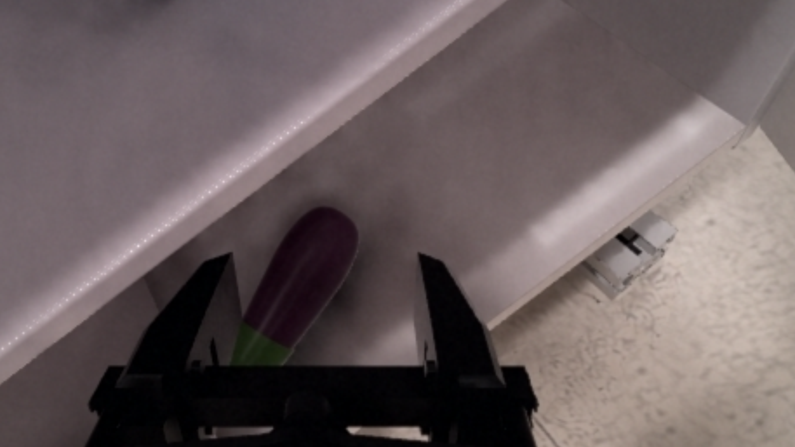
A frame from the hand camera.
How far forward, along the gripper's axis, is the purple toy vegetable located at (313,280) from the tips of the jaws (inches)? Number only.
1.2
How far into the scene is point (684,110), counting from the camera (inches)? Number only.
8.3
In the wrist camera image, does the gripper need to move up or down to point straight at point (684,110)?
up
gripper axis vs the purple toy vegetable located at (313,280): inside 0.39 inches?
No
Side offset from my fingertips to point (684,110) (inches)? Number only. Positive means right.
5.4
If the hand keeps moving straight where it points, how far until the fingertips are level with point (677,33) (inches)? Number only.
3.1
For point (677,33), give the up-or-down offset from the gripper's boresight in the wrist image. Use inches. Number only. Use signs: + is up.
2.3
